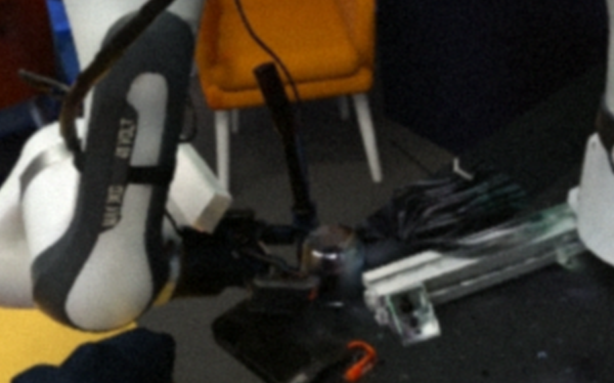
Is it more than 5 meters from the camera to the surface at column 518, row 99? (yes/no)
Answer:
no
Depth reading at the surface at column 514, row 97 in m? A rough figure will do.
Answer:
2.2
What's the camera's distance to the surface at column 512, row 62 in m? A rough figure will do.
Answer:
2.2
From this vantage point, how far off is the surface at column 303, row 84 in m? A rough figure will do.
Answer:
2.2
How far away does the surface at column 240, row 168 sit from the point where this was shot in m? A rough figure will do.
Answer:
2.6
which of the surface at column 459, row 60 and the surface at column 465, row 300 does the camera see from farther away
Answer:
surface at column 459, row 60
